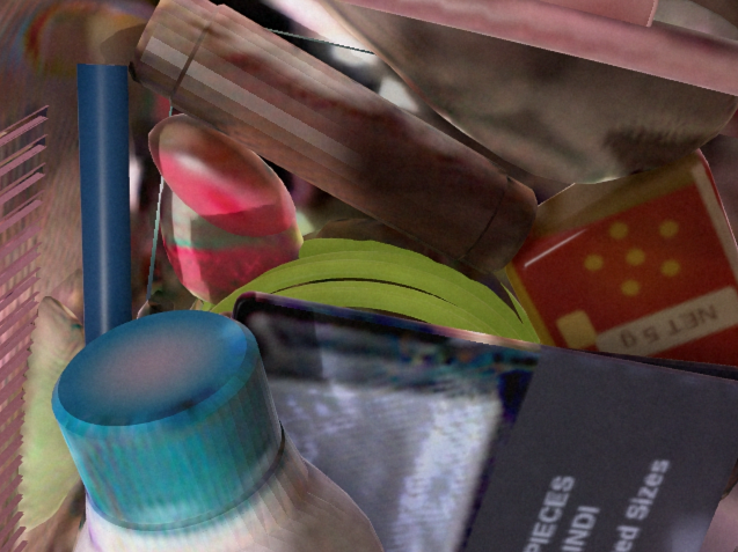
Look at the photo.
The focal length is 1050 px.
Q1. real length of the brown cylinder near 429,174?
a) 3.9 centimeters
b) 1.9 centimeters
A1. a)

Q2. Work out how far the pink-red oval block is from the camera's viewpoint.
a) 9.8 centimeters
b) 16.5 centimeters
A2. b)

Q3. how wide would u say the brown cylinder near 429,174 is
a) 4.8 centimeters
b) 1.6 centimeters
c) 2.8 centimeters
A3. b)

